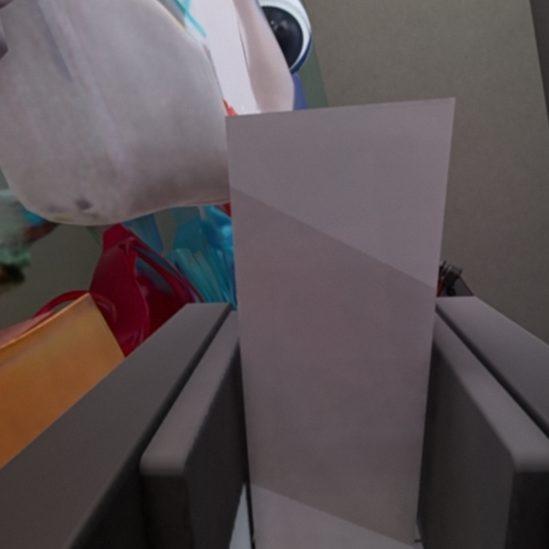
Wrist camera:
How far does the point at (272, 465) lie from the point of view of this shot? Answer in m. 0.050 metres
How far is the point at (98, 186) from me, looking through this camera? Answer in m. 0.209 metres
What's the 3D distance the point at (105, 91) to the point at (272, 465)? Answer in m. 0.201 metres
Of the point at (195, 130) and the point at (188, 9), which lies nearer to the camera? The point at (195, 130)
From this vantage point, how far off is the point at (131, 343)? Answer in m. 0.231 metres
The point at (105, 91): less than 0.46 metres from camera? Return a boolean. True
